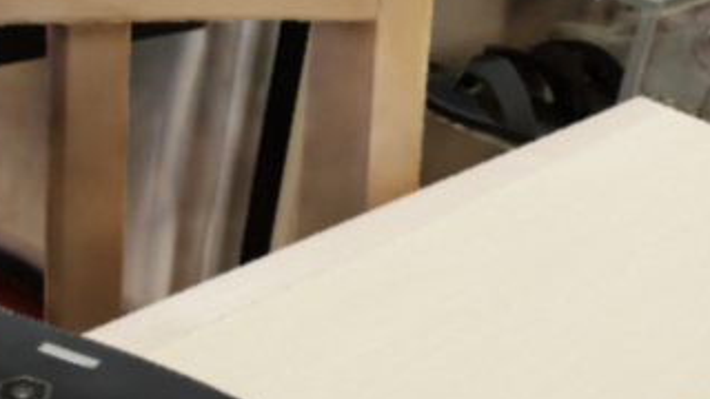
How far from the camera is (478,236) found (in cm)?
48.6

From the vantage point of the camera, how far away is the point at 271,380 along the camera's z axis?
1.251ft

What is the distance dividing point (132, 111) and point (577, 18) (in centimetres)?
65.8

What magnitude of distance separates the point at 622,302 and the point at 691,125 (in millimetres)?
195

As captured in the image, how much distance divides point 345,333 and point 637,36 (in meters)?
1.090

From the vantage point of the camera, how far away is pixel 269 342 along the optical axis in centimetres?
39.9

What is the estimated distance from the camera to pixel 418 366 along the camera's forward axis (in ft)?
1.314

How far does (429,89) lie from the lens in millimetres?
1649

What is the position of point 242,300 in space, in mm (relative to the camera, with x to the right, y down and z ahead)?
(-31, 28, 417)

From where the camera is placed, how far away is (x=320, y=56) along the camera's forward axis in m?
0.534

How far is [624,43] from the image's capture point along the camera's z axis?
1768mm

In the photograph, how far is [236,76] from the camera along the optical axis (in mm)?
1529

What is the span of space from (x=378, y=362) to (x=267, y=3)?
0.146m

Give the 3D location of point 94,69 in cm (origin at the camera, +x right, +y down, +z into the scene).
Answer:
(-8.0, -4.0, 47.6)
